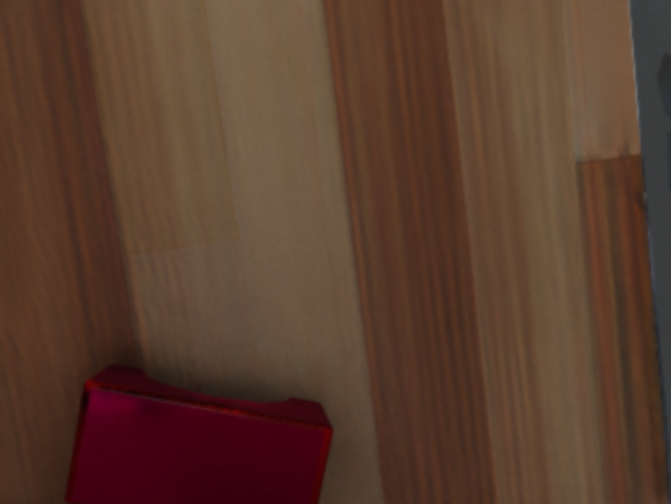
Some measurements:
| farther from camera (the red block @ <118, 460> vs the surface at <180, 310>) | The surface at <180, 310> |
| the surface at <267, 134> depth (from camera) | 194 millimetres |
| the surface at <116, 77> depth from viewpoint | 190 millimetres |
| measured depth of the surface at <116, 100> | 190 millimetres |
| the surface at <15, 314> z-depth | 187 millimetres |
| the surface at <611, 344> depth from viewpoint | 204 millimetres |
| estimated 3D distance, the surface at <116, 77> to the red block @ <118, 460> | 98 millimetres |
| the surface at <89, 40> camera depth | 189 millimetres |
